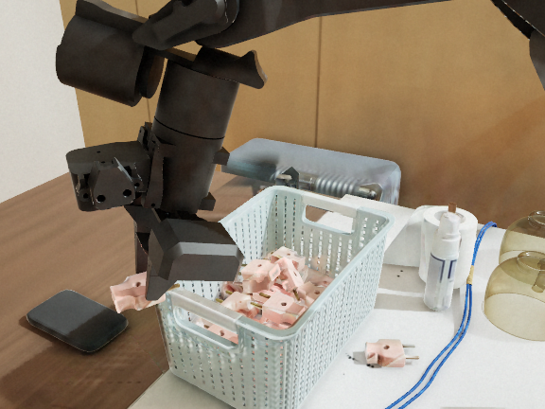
Measured point to point, the black power bank at (95, 325) and the light blue basket at (321, 336) are thirty-one centimetres apart.
The distance between the camera and the light blue basket at (321, 336) comes out to fifty-two centimetres.
From the look of it, the cylindrical container at (448, 242) is sixty-three centimetres from the camera.
Seen from the camera, of the surface at (407, 172) and the amber glass container at (538, 308) the further one is the surface at (407, 172).
From where the picture was taken, the pink plug at (131, 289) is about forty-five centimetres away.
The camera is separated from the blue cable at (468, 285) by seventy centimetres.
The black power bank at (95, 325) is at a depth of sixty-six centimetres.
The camera is separated from the surface at (524, 63) by one hundred nineteen centimetres.
